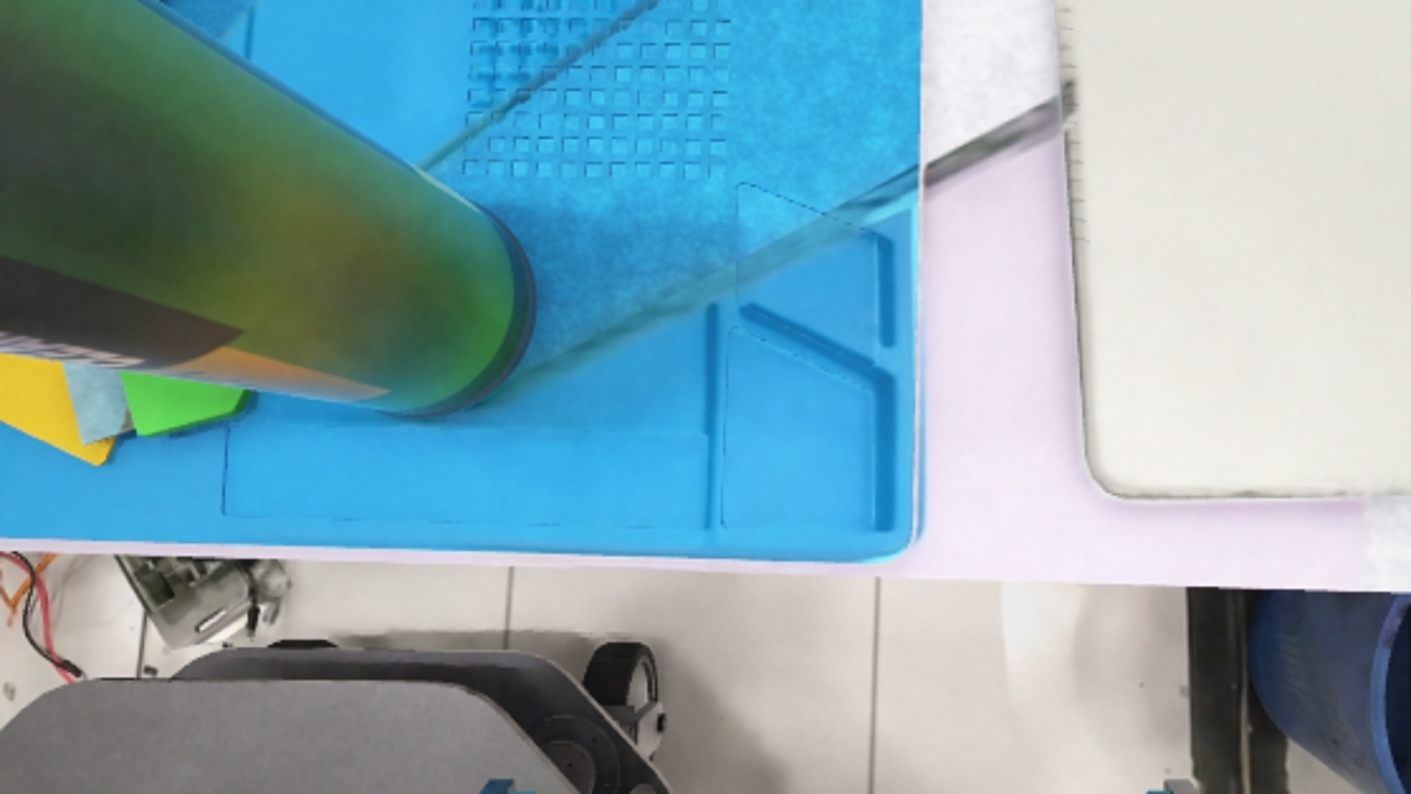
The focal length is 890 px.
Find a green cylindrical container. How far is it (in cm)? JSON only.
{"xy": [67, 102], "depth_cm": 10.3}
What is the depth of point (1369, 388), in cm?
21.8
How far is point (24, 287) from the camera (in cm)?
10.9
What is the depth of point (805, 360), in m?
0.229
